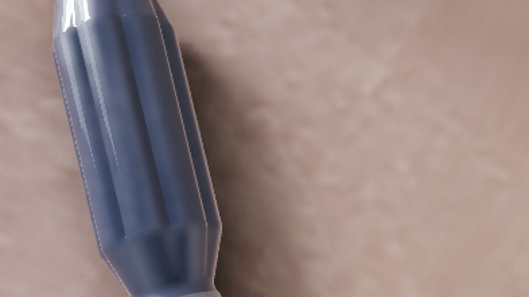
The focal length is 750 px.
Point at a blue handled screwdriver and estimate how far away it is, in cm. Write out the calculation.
Location: (142, 110)
Opposite edges: (94, 231), (216, 202)
Size in pixels = sqrt((216 - 94)^2 + (231 - 202)^2) = 125 px
Actual size ≈ 2.6 cm
Distance = focal length * actual size / size in pixels = 750 * 2.6 / 125 = 15.6 cm
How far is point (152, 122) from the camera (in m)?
0.158
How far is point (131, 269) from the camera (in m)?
0.155
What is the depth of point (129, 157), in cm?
15.4
